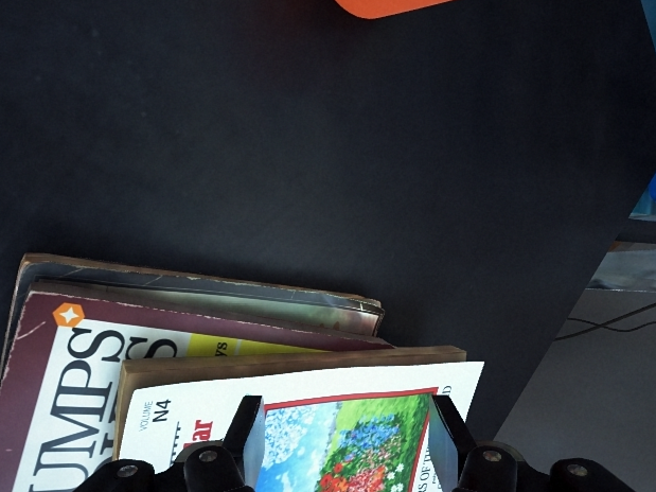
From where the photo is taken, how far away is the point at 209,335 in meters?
0.212

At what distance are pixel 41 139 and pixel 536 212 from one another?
0.335 m

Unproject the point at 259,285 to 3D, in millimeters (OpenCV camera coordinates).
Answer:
(-33, 19, 235)

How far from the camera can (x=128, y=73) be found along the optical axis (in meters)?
0.210

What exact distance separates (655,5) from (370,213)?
1.796 ft

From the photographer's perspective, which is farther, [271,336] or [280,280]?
[280,280]

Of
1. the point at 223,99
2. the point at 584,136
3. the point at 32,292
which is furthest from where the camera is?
the point at 584,136

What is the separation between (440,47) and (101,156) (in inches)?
8.45

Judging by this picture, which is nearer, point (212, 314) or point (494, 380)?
point (212, 314)

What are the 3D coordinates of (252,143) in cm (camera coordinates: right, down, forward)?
(-3.8, -5.2, 24.4)

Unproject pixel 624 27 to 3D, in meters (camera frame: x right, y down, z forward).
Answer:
(0.261, -0.192, 0.422)

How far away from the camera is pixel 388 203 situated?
296 mm

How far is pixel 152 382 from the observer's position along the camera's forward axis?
187 millimetres

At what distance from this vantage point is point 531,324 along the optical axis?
1.280 feet

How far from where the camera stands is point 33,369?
0.583ft

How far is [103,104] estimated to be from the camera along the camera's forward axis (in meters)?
0.206

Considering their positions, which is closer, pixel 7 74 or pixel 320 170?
pixel 7 74

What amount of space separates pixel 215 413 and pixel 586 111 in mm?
379

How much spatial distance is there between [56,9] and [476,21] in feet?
0.822

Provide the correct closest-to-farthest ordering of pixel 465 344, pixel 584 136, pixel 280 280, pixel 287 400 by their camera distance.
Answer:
pixel 287 400, pixel 280 280, pixel 465 344, pixel 584 136

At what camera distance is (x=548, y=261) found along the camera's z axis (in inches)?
15.53

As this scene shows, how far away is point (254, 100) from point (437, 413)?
0.170 metres

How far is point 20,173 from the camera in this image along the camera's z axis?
19.3 centimetres
